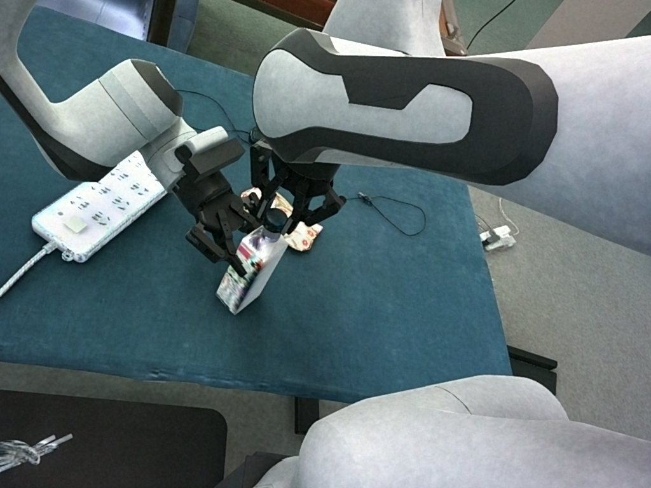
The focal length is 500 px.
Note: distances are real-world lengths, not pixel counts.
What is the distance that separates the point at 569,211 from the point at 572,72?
6.5 centimetres

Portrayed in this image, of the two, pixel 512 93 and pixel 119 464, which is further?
pixel 119 464

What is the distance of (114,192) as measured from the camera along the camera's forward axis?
80.0 cm

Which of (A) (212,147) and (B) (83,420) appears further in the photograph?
(B) (83,420)

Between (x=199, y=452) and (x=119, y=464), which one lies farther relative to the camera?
(x=199, y=452)

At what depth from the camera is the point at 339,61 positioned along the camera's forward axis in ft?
1.044

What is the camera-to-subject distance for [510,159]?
23.4 centimetres

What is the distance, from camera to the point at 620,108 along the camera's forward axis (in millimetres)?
214

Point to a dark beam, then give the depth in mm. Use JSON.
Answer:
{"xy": [532, 359], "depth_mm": 1933}

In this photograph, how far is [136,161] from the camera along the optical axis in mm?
852

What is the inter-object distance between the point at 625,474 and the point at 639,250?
117mm

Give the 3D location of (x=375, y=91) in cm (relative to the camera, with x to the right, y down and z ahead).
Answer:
(2.9, -8.9, 29.0)

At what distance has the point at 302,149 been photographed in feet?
1.184

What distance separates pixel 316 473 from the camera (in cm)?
34.9

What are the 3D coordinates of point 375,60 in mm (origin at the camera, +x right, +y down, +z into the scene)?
(29, -108, 294)

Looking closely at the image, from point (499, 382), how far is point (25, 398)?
1.081 metres

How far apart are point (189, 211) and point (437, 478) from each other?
52.5 cm

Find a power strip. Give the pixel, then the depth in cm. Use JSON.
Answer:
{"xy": [487, 238], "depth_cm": 221.2}

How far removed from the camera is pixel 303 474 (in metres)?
0.361
